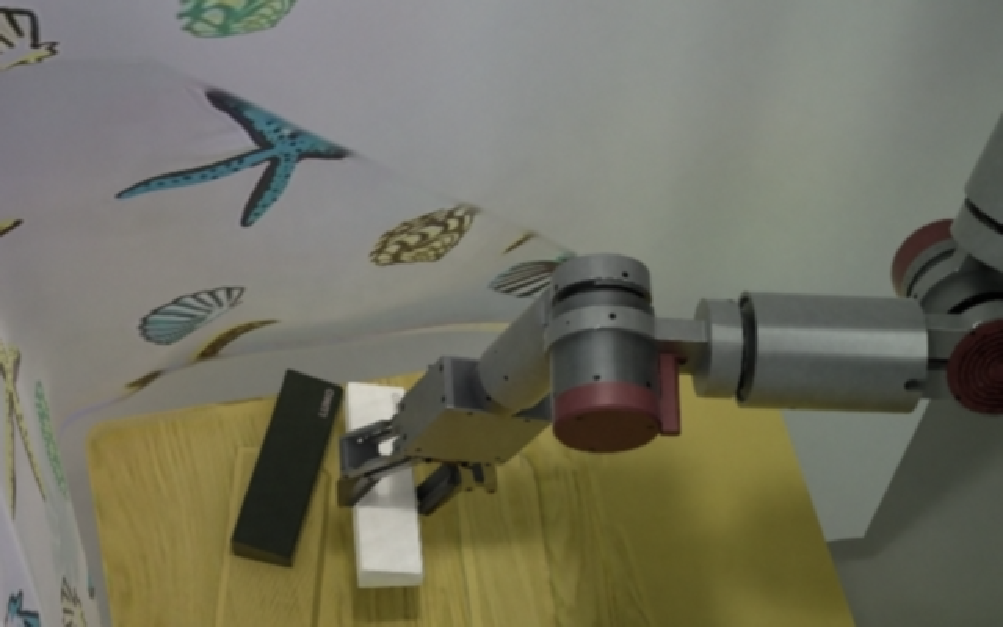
The real width of the black rectangular box at (x=296, y=480) is roughly 0.05 meters.
Tip to tip, the black rectangular box at (x=296, y=480) measures about 0.16 meters.
